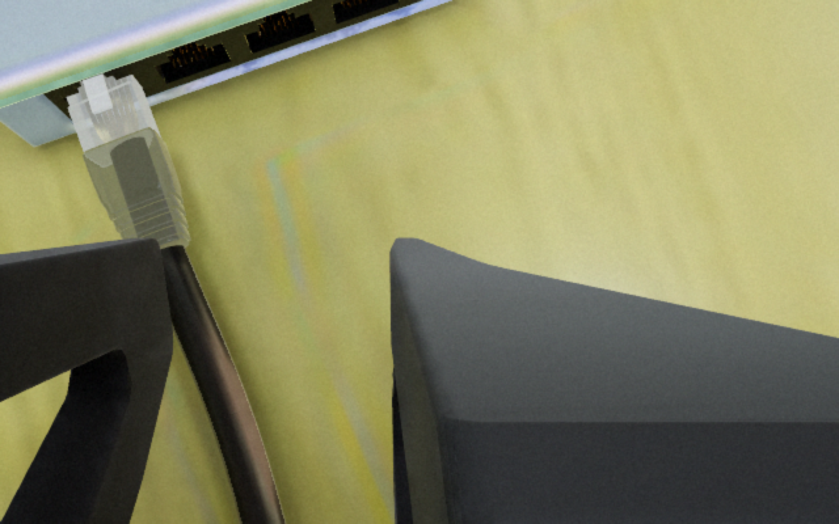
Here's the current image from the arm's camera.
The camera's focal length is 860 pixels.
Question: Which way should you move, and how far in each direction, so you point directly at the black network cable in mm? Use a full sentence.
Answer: The in-plane displacement between the gripper axis and the black network cable amounts to 17 mm left and 29 mm down.

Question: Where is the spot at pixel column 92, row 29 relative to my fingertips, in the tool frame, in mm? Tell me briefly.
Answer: You'd move 36 mm left, 19 mm up and 52 mm forward.

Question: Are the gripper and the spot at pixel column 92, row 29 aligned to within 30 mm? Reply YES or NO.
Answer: NO

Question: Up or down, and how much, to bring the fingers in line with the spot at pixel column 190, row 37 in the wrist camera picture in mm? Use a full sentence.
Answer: From the hand camera's perspective, the spot at pixel column 190, row 37 is offset from the gripper centerline by 18 mm up.

